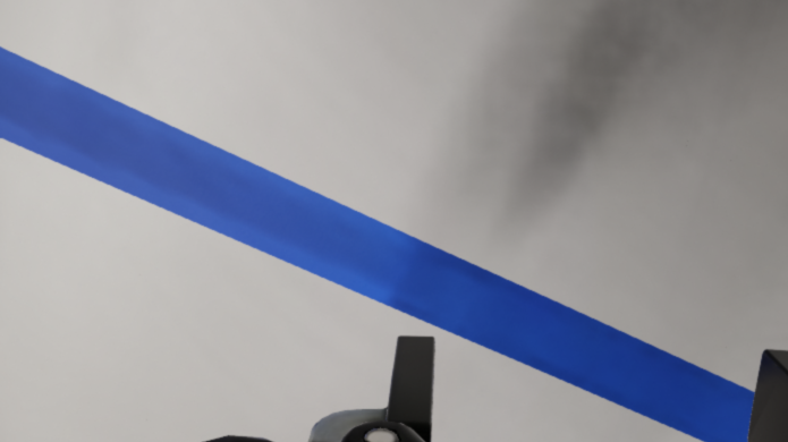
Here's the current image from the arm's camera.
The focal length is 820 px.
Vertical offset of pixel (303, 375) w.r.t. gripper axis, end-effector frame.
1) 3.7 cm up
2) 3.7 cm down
2
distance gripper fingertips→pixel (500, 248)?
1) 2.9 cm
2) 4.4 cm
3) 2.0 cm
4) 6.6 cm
4
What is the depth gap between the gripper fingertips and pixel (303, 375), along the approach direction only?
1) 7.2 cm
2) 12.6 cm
1
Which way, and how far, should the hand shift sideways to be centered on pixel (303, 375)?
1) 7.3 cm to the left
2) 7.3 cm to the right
1
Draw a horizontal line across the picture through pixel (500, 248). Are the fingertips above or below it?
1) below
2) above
1
